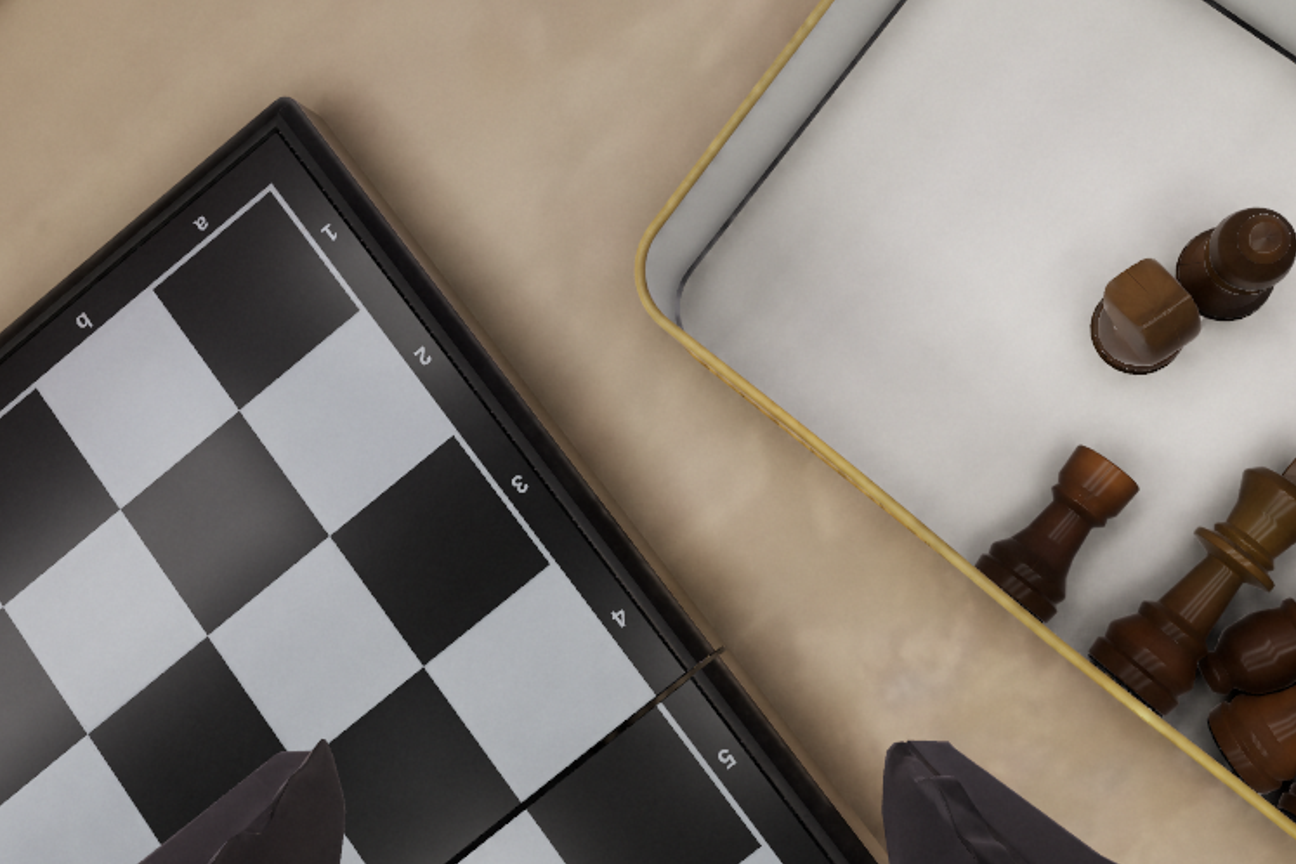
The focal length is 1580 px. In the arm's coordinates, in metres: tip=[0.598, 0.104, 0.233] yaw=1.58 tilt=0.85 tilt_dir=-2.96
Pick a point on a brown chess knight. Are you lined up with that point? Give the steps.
Brown chess knight: at (1125, 332)
Where the gripper would land if lowered straight down: (795, 615)
Gap right in the image: about 0.060 m
Gap up in the image: about 0.050 m
Image right, in the arm's axes = (cos(yaw), sin(yaw)) = (cos(1.58), sin(1.58)) = (-0.009, 1.000)
Image up, in the arm's axes = (-sin(yaw), cos(yaw)) = (-1.000, -0.009)
Move = gap right * image right + gap up * image up = 0.060 * (-0.009, 1.000) + 0.050 * (-1.000, -0.009) = (-0.051, 0.060) m
New position = tip + move = (0.598, 0.104) + (-0.051, 0.060) = (0.547, 0.164) m
Length of the move = sqrt((-0.051)^2 + 0.060^2) = 0.079 m
Lined up (within 0.02 m)? 0.079 >= 0.02, so no
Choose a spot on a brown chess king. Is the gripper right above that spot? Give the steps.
Brown chess king: at (1255, 531)
Where the gripper would land if lowered straight down: (795, 615)
Gap right in the image: about 0.082 m
Gap up in the image: about 0.015 m
Image right, in the arm's axes = (cos(yaw), sin(yaw)) = (cos(1.58), sin(1.58)) = (-0.009, 1.000)
Image up, in the arm's axes = (-sin(yaw), cos(yaw)) = (-1.000, -0.009)
Move = gap right * image right + gap up * image up = 0.082 * (-0.009, 1.000) + 0.015 * (-1.000, -0.009) = (-0.016, 0.082) m
New position = tip + move = (0.598, 0.104) + (-0.016, 0.082) = (0.582, 0.186) m
Length of the move = sqrt((-0.016)^2 + 0.082^2) = 0.084 m
Lined up (within 0.02 m)? 0.084 >= 0.02, so no
